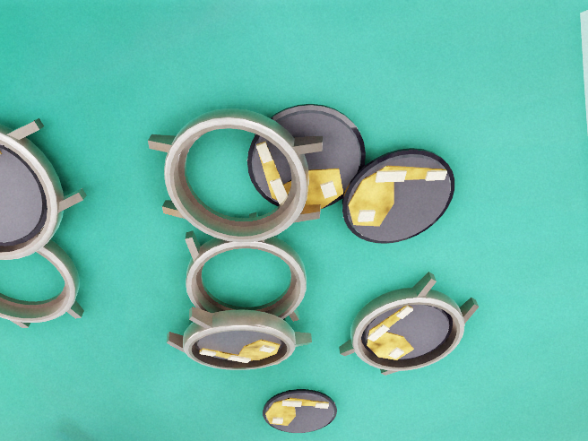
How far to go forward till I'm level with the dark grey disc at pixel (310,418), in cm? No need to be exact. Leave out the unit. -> 8
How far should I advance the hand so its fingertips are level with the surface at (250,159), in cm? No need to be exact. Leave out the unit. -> 8
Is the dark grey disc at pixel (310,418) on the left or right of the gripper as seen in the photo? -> right
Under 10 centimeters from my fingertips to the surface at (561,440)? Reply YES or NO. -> NO
